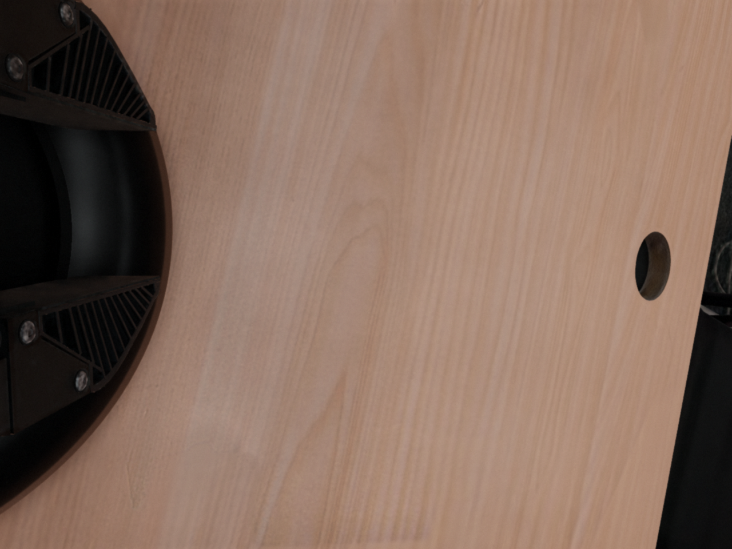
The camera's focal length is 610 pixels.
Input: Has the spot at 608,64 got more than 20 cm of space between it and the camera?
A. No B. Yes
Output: B
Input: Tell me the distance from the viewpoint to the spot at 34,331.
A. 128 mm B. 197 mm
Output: A
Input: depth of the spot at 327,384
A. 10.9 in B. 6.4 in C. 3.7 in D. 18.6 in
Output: A
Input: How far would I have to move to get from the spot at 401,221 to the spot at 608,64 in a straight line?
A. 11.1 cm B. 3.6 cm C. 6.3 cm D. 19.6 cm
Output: D
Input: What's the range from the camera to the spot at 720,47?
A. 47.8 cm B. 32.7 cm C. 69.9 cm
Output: A
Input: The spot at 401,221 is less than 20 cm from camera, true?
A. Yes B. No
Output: B
